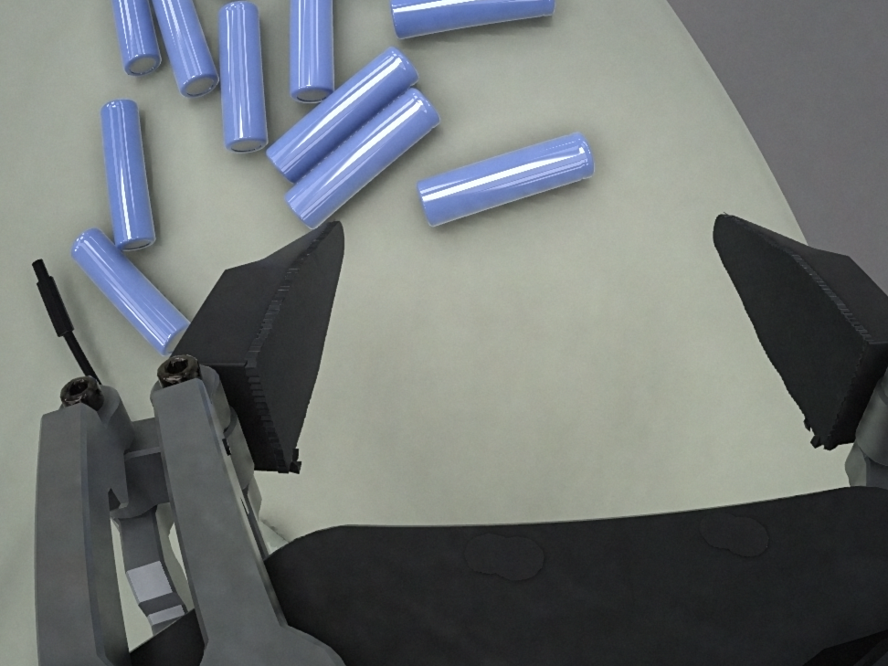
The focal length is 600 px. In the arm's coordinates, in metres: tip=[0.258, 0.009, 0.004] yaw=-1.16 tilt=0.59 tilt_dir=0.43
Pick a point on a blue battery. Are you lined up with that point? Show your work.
Blue battery: at (486, 188)
Where the gripper would land: (509, 261)
Error right in the image ~ -0.008 m
Error up in the image ~ 0.024 m
Image right, in the arm's axes = (cos(yaw), sin(yaw)) = (cos(-1.16), sin(-1.16)) = (0.399, -0.917)
Image up, in the arm's axes = (-sin(yaw), cos(yaw)) = (0.917, 0.399)
Move = error right * image right + error up * image up = -0.008 * (0.399, -0.917) + 0.024 * (0.917, 0.399) = (0.019, 0.017) m
Target = tip + move = (0.258, 0.009) + (0.019, 0.017) = (0.277, 0.026) m
Distance to move = sqrt(0.019**2 + 0.017**2) = 0.025 m
Lined up (within 0.02 m)? 0.025 >= 0.02, so no
